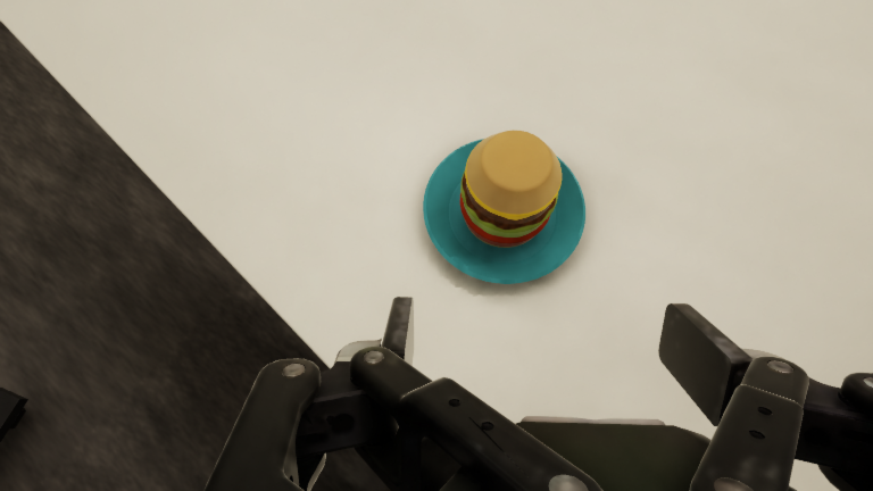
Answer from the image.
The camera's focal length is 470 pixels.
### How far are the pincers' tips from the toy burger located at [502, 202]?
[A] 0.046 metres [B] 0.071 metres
B

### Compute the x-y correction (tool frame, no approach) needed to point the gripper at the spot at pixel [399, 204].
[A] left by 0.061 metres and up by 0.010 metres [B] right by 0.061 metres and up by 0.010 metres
A

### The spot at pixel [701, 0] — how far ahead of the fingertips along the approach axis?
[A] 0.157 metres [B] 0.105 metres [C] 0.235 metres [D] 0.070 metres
C

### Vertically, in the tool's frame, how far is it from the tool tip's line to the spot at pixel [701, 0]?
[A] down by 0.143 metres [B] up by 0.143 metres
B

